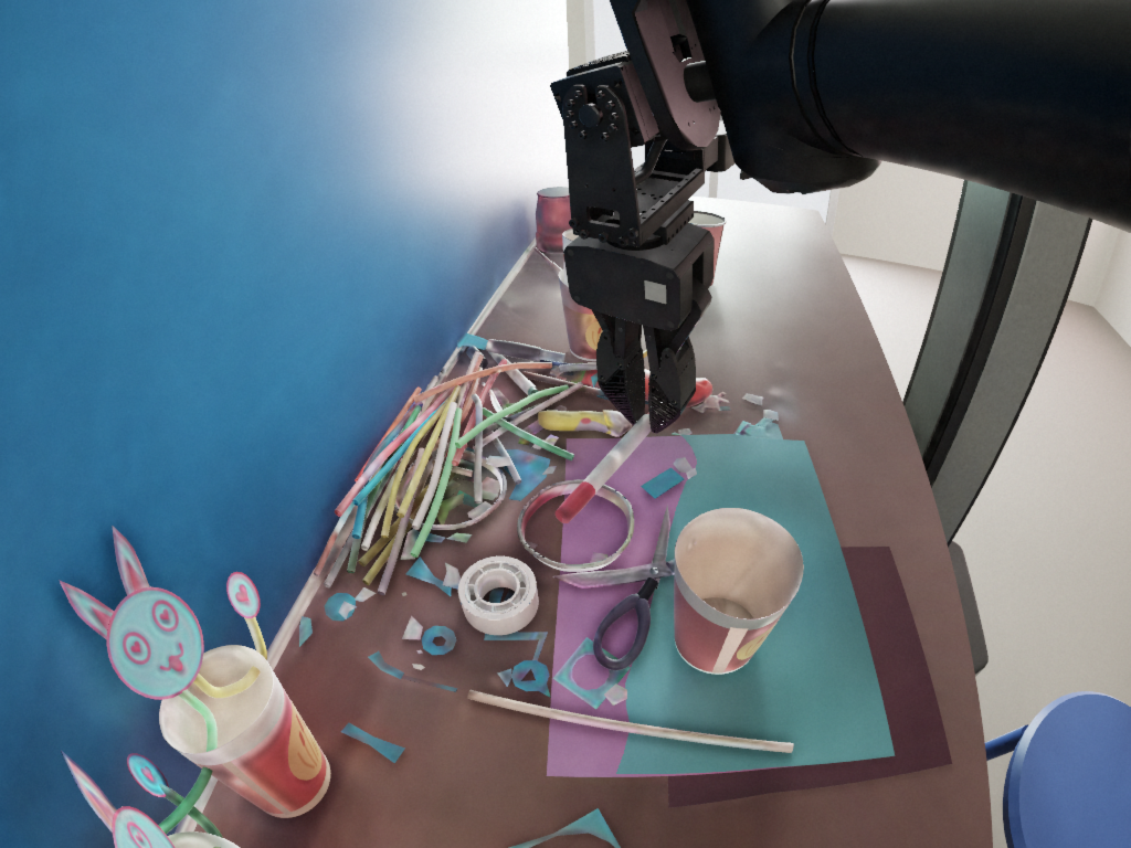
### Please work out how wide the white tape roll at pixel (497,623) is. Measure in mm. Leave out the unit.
50

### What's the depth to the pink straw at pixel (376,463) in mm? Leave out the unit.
441

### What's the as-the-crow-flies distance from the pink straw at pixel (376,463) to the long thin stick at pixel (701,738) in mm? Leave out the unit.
313

